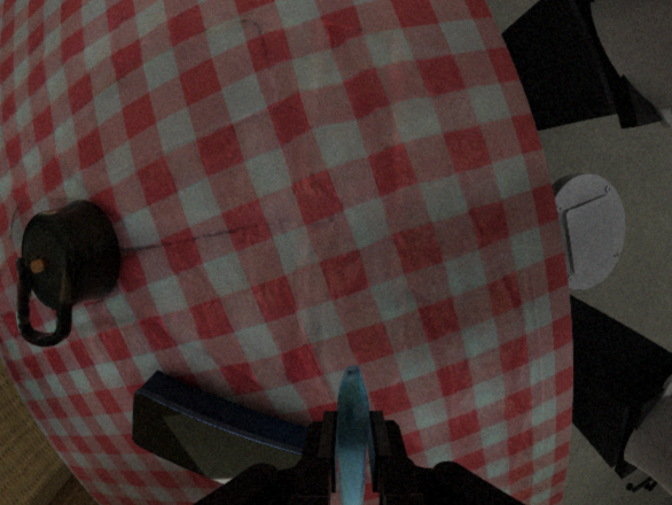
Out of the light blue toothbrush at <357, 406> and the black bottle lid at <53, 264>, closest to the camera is the light blue toothbrush.
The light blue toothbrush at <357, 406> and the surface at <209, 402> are 18 cm apart.
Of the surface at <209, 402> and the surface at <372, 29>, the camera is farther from the surface at <209, 402>.
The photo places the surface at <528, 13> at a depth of 26 cm.
